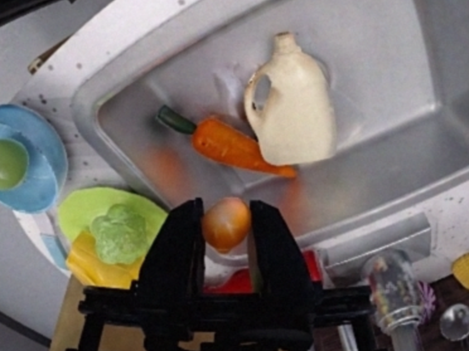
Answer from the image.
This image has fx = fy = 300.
Edge to edge, how wide is the orange toy seen at [231, 228]? Answer: around 2.0 centimeters
Edge to edge, how wide is the cream toy detergent bottle seen at [301, 102]? Answer: around 5.9 centimeters
What distance separates the green toy seen at [3, 161] from the cream toy detergent bottle seen at [301, 102]? Answer: around 18.8 centimeters
Who is nearer to the camera, the green toy seen at [3, 161] or the cream toy detergent bottle seen at [301, 102]? Answer: the green toy
Which of these two is further from the camera: the orange toy seen at [231, 228], the orange carrot seen at [241, 149]? Answer: the orange carrot
